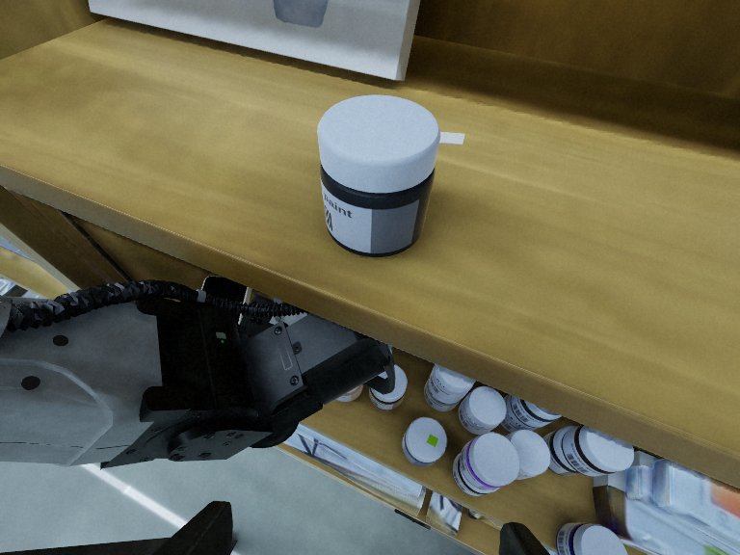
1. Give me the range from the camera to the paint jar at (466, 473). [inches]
Approximately 13.8 in
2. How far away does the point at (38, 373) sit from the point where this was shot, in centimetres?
Approximately 12.1 cm
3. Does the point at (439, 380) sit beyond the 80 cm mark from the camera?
Nope
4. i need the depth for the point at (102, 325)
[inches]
Approximately 5.8 in
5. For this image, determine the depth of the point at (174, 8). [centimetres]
Approximately 27.1 cm
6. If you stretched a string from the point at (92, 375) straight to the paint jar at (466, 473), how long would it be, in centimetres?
Approximately 34.4 cm
